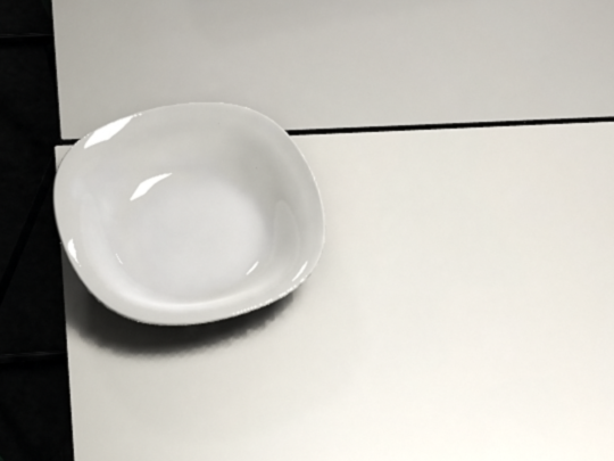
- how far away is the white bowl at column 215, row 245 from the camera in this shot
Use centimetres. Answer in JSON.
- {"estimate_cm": 175}
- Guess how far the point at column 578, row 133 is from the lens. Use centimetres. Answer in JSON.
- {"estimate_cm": 185}
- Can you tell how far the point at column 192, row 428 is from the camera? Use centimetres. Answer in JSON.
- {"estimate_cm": 166}
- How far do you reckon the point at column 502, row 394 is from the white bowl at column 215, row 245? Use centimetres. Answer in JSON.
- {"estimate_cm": 26}
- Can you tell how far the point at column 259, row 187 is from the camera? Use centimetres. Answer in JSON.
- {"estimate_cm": 178}
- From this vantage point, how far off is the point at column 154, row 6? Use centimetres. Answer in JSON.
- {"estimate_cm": 189}
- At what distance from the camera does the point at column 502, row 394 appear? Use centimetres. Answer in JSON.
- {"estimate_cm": 170}
